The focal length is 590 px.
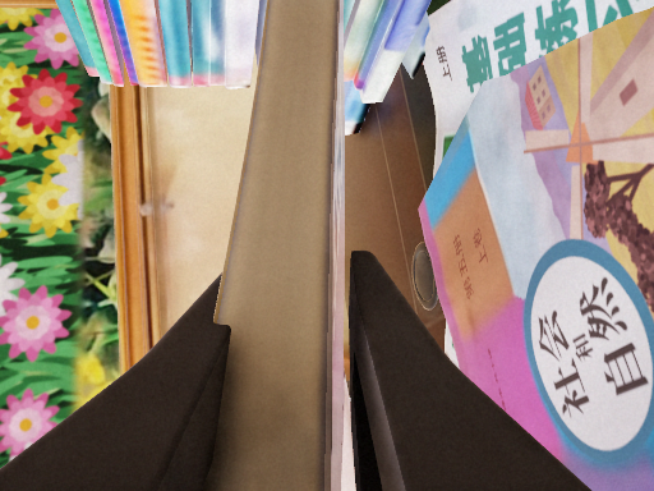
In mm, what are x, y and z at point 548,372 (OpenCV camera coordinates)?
(90, 52, 238)

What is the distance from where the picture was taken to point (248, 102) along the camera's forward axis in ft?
2.896

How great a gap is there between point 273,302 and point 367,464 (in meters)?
0.027

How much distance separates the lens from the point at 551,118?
0.733 ft

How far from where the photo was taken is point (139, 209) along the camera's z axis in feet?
2.531

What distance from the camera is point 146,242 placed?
755 mm

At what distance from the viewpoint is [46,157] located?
2.590ft

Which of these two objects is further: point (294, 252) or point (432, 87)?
point (432, 87)

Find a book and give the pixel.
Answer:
(392, 51)

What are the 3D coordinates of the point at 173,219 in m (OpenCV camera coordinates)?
(-0.210, -0.036, 0.800)

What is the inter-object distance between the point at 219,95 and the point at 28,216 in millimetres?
316

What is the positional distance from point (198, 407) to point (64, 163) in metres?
0.827

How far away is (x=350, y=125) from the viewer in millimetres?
631

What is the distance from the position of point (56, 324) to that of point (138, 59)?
19.48 inches

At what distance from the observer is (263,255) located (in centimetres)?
6.7

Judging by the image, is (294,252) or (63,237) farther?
(63,237)

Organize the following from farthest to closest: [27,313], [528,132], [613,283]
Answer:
1. [27,313]
2. [528,132]
3. [613,283]

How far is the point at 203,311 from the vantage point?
0.216 feet
